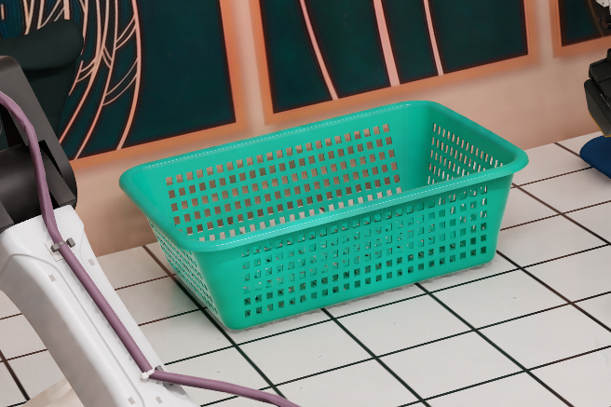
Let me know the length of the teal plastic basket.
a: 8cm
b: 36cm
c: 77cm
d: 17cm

b

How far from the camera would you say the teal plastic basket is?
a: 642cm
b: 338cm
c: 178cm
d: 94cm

c

